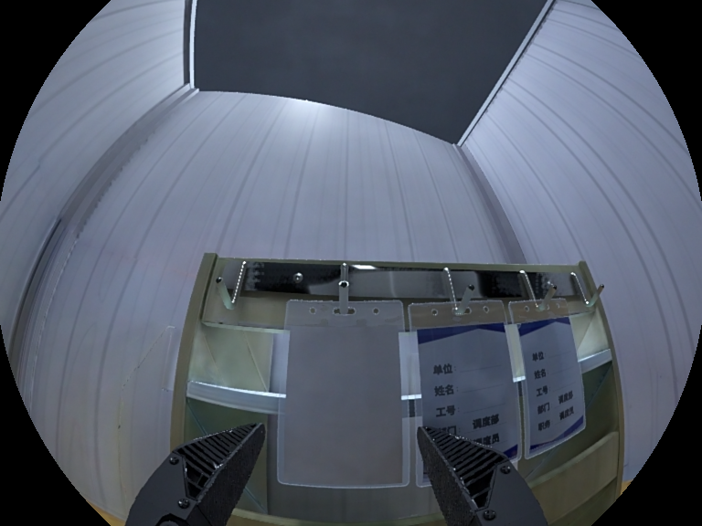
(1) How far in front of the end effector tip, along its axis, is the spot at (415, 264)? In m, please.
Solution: 0.069 m
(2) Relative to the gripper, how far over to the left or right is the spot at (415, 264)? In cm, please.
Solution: Right by 5.8 cm
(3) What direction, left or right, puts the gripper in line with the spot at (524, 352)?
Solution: Right
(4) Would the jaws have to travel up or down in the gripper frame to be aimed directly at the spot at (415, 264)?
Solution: Up
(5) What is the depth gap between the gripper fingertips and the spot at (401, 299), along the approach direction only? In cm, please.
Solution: 5.2 cm
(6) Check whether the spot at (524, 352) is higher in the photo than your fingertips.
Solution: Yes
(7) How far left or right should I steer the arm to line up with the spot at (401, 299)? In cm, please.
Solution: Right by 4.3 cm
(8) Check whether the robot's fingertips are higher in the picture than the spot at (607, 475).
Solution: Yes
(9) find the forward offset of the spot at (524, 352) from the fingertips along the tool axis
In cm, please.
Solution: 0.9 cm
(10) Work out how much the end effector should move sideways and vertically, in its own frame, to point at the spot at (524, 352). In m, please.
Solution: Right by 0.126 m; up by 0.031 m
